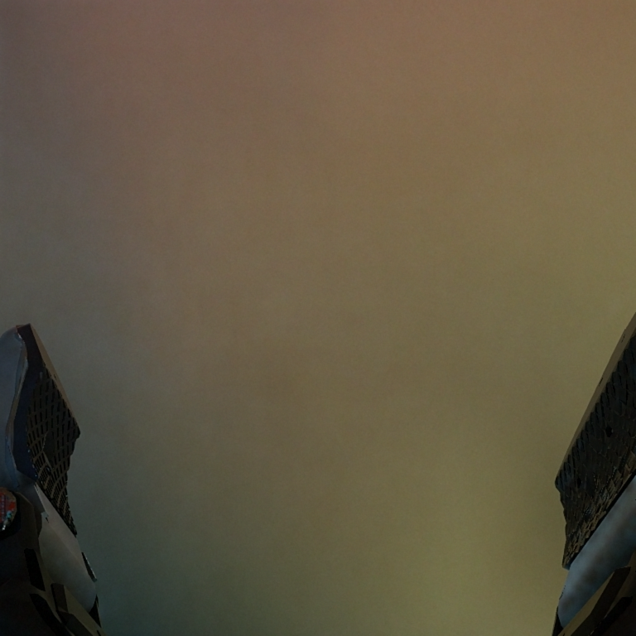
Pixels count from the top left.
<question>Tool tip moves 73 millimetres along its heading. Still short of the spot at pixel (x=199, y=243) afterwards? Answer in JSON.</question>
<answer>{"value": true}</answer>
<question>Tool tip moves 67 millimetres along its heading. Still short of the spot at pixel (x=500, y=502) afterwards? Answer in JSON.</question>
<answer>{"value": false}</answer>
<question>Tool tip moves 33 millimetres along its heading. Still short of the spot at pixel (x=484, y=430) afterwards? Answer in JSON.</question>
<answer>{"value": true}</answer>
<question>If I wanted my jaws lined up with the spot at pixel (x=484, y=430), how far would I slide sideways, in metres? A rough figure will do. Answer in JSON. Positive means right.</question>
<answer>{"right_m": 0.07}</answer>
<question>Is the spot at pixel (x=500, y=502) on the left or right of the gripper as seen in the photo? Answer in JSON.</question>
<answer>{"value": "right"}</answer>
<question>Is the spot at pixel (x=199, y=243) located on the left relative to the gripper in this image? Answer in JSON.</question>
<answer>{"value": true}</answer>
